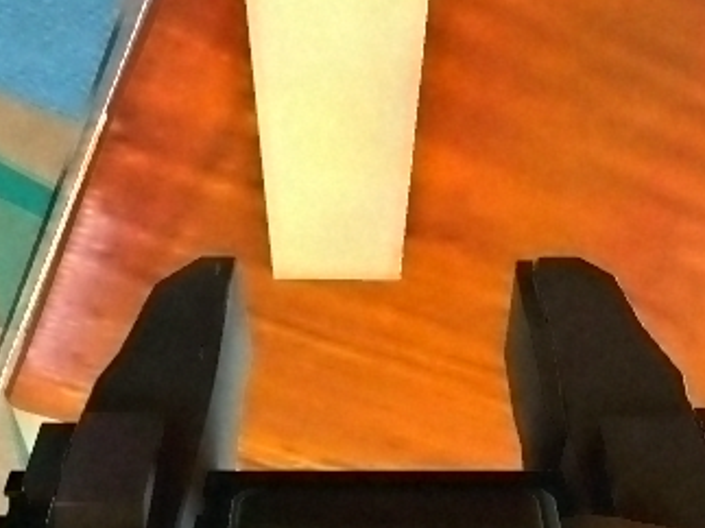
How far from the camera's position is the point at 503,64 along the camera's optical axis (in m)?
0.166

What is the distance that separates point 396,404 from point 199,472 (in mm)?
137

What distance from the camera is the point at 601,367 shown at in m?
0.117

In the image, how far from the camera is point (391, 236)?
7.51 inches

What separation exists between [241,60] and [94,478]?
0.091m

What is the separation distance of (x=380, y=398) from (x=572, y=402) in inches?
5.11

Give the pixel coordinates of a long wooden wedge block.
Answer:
(335, 169)

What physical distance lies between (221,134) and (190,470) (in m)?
0.089

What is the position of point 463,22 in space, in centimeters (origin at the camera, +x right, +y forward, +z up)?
(2.1, 15.9, 4.6)

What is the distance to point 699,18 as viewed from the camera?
6.24 inches

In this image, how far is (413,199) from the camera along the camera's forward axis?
190mm

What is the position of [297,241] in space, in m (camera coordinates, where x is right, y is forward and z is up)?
(-0.012, 0.192, 0.006)

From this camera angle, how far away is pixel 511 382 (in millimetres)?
139

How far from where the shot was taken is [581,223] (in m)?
0.195

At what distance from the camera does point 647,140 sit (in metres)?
0.178
